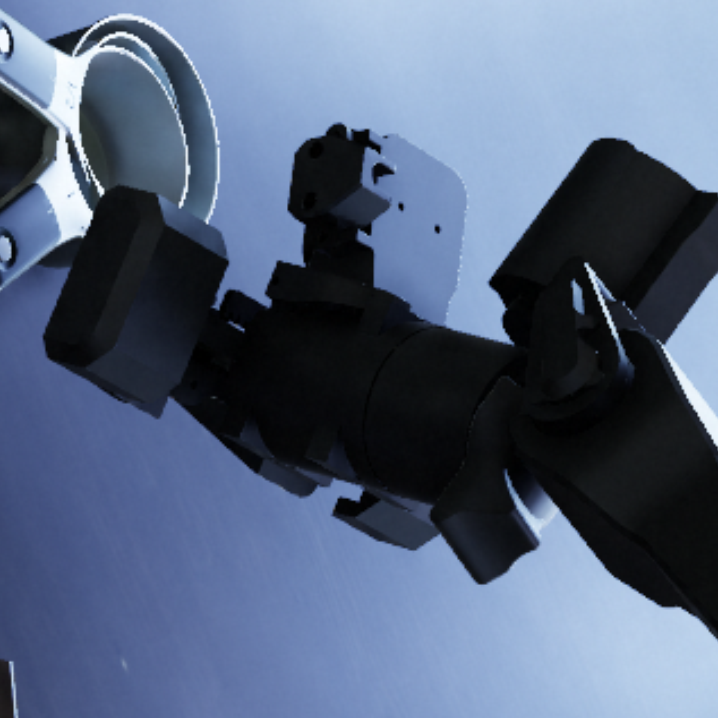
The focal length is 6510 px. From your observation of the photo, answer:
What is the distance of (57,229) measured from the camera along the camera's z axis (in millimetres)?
2205

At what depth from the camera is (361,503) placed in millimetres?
2195

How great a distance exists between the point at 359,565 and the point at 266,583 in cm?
5.8

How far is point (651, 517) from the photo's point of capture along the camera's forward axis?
1.99 m

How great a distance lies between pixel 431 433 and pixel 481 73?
0.45 m

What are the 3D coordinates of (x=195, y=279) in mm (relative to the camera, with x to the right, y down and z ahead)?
(-53, -26, 2109)

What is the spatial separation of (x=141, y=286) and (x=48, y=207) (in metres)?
0.12

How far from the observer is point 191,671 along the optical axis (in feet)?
7.56

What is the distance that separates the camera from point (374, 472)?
82.83 inches

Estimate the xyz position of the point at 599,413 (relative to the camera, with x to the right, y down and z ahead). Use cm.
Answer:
(7.4, 1.7, 201.2)

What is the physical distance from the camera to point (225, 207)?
236.2 centimetres

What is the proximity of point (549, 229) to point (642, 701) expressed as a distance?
0.47 meters

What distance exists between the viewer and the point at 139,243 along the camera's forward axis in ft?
6.87

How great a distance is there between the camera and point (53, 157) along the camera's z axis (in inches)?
87.06
